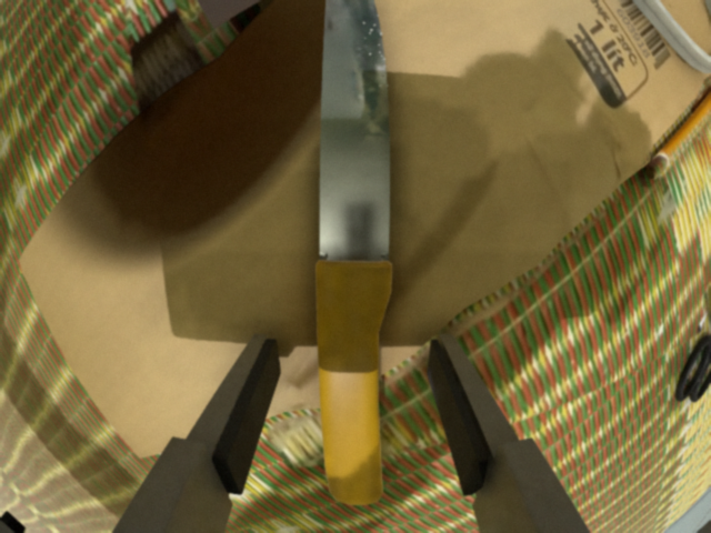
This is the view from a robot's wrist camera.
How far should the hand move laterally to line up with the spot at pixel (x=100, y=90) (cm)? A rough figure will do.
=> left by 10 centimeters
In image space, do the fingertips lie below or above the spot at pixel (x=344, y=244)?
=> below
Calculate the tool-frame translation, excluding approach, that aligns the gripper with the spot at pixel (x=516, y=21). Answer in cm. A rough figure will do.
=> right by 5 centimeters, up by 11 centimeters
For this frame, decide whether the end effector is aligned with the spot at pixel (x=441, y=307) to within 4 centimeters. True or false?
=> true
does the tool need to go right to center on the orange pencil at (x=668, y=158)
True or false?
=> true
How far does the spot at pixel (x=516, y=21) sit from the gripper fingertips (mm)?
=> 121 millimeters
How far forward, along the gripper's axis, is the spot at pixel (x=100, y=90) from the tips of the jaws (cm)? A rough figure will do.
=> 3 centimeters
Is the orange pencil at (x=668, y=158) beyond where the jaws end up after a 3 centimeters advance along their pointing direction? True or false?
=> false
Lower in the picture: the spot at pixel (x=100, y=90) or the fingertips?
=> the fingertips
